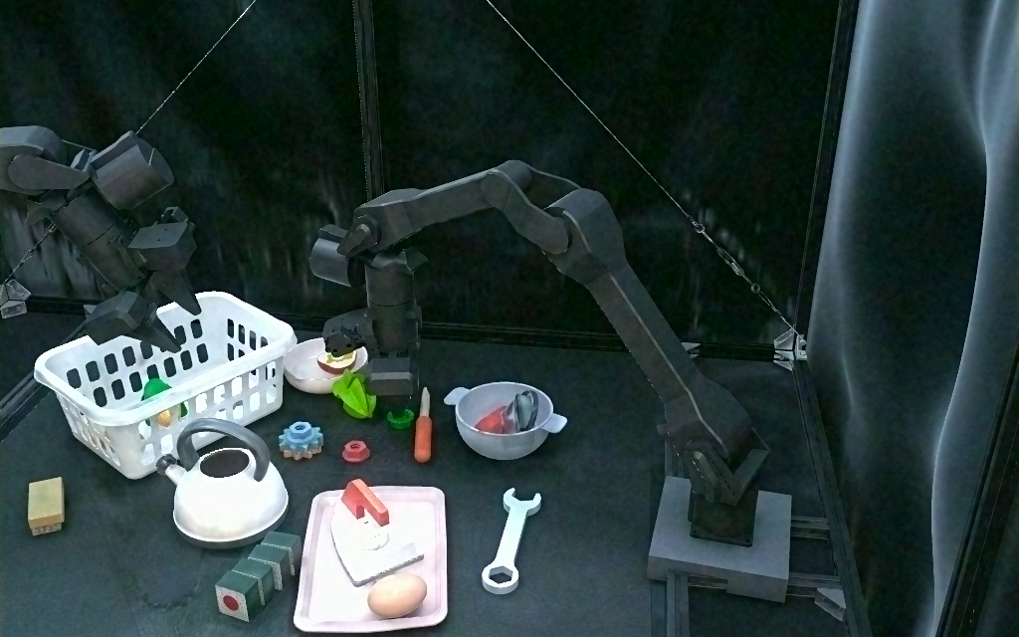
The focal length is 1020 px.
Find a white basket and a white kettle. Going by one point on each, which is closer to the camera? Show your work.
White basket: pixel (77, 353), depth ≈ 127.2 cm
White kettle: pixel (237, 478), depth ≈ 110.7 cm
Comparison: 110.7 < 127.2
Answer: white kettle
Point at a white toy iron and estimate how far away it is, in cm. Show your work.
Position in the image: (355, 527)
Opposite edges: (336, 552), (391, 517)
Size in pixels = sqrt((391 - 336)^2 + (552 - 517)^2) = 65 px
True size ≈ 6.8 cm
Depth = focal length * true size / size in pixels = 1020 * 6.8 / 65 = 106.7 cm
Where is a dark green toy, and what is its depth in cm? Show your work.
Position in the image: (236, 601)
Opposite edges: (215, 588), (261, 603)
Size in pixels = sqrt((261 - 215)^2 + (603 - 588)^2) = 48 px
True size ≈ 4.9 cm
Depth = focal length * true size / size in pixels = 1020 * 4.9 / 48 = 104.1 cm
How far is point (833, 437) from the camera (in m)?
1.352
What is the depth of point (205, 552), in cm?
110.1
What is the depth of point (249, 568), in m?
1.027
